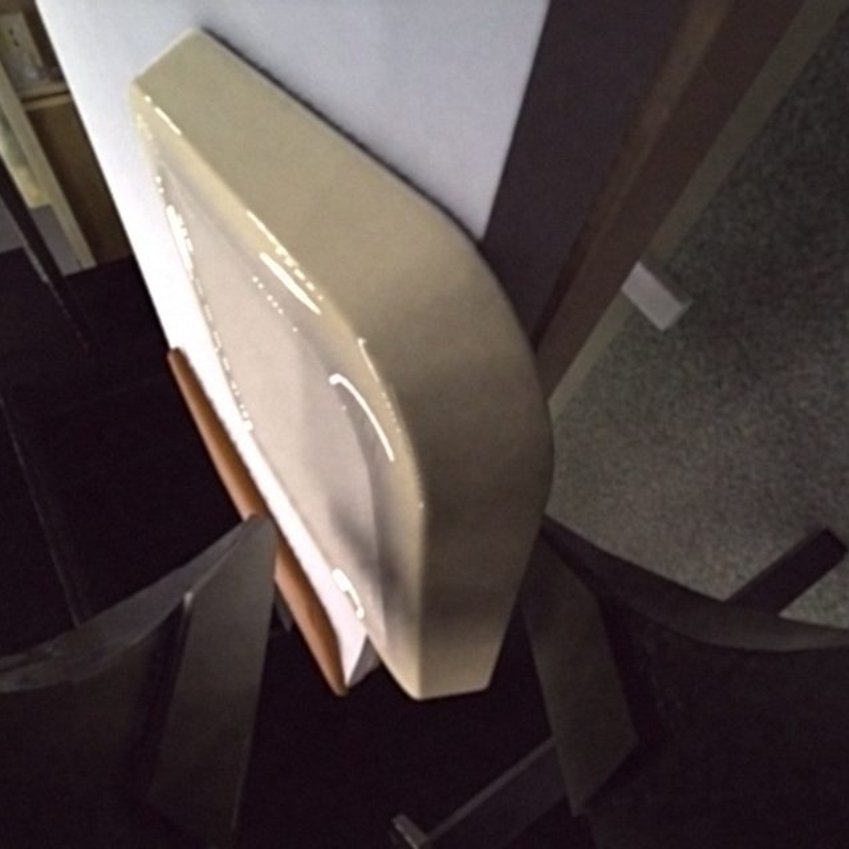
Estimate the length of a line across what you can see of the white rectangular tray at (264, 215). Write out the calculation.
True size ≈ 13.6 cm
Edge pixels: (182, 33), (516, 600)
Size in pixels = √((516 - 182)² + (600 - 33)²) = 658 px
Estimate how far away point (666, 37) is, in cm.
6.1
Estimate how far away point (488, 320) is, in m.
0.072
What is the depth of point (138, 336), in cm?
167.7
